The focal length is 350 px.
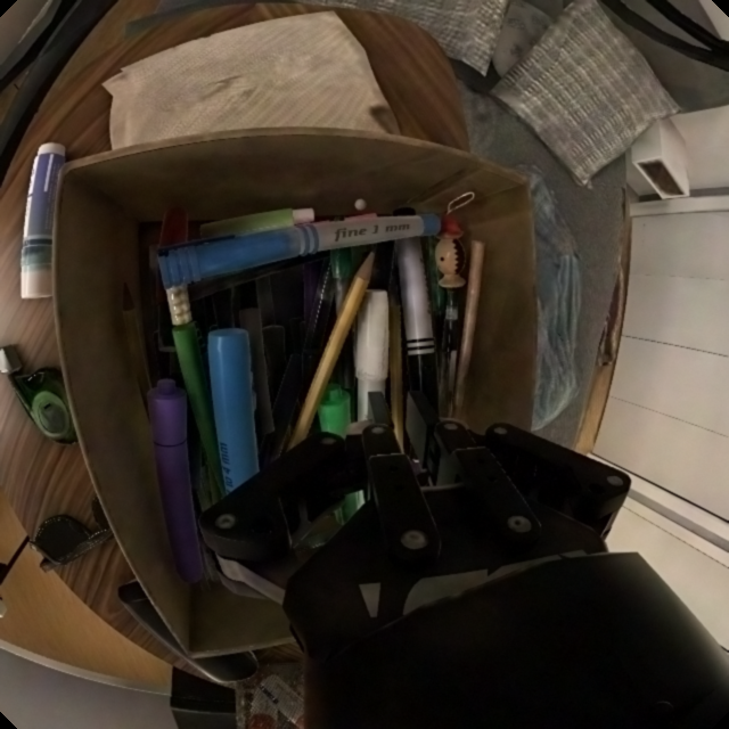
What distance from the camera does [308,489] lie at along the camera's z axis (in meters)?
0.11

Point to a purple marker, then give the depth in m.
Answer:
[179,531], 0.139 m

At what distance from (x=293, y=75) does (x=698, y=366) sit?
6.488 ft

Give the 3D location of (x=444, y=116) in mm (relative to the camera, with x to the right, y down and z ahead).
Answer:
(64, -199, 224)

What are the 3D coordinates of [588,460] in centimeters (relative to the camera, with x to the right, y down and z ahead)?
(7.6, 3.3, 9.8)

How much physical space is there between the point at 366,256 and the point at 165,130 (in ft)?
0.52

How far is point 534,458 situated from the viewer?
10.7 centimetres

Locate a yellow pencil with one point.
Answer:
(336, 344)

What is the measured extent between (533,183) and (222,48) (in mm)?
811

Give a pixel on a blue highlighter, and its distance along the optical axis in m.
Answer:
(237,371), 0.131 m

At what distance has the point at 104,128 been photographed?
0.469 feet

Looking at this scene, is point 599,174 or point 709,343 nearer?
point 599,174

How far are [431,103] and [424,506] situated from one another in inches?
11.11

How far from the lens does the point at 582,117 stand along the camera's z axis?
0.59 metres

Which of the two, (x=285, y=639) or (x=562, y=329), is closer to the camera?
(x=285, y=639)

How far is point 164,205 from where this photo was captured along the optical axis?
0.14m

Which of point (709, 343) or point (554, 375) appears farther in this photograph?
point (709, 343)

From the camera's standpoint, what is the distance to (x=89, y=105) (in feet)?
0.44

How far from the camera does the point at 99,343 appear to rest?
4.53 inches

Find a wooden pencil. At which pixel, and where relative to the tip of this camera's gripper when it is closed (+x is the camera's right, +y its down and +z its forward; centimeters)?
[472,310], offset (4.5, -5.2, 1.2)

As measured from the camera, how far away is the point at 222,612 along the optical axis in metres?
0.15
